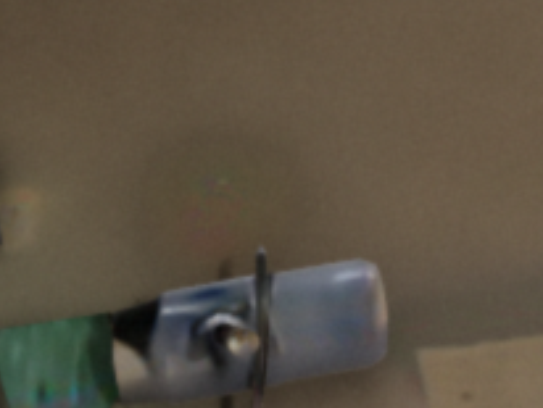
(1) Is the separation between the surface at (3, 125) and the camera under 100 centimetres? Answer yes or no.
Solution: yes
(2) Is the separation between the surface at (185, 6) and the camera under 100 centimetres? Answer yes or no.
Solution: yes
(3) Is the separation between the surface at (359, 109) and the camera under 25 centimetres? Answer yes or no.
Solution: no
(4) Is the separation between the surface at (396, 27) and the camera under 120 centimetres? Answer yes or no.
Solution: yes
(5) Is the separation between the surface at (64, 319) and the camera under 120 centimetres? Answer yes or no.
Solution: yes
